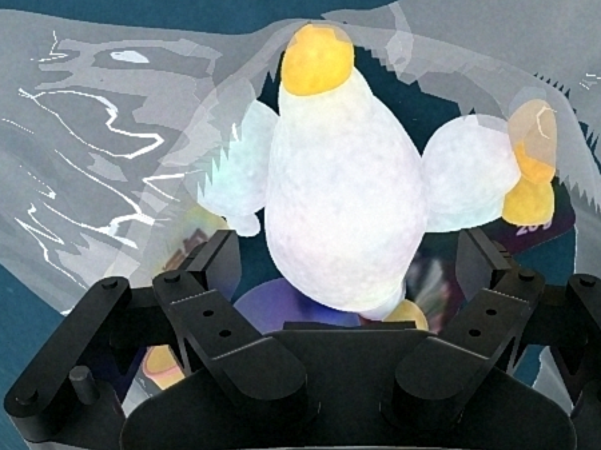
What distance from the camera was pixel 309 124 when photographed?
0.415 ft

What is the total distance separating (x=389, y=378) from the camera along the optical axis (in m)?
0.071

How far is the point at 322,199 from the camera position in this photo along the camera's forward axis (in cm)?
13.1

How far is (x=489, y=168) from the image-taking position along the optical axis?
0.414ft

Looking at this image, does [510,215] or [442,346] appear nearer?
[442,346]

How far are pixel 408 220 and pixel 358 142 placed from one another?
0.034 meters

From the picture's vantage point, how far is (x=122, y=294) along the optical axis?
0.333 feet

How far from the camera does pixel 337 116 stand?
12.4cm

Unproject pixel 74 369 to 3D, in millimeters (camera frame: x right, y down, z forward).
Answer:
(-48, 31, 71)

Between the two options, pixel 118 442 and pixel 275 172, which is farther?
pixel 275 172

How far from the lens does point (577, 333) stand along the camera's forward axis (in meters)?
0.091

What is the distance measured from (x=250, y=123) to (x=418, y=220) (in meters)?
0.076

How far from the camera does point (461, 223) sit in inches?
5.93

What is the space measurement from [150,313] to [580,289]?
12.0cm

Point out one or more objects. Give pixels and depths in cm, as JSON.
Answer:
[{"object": "bag", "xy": [100, 127], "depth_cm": 11.8}]

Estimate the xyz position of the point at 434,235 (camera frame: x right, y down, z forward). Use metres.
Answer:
(0.064, 0.006, 0.181)

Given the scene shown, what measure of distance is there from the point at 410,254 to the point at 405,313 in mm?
37

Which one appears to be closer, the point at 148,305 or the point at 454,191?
the point at 148,305
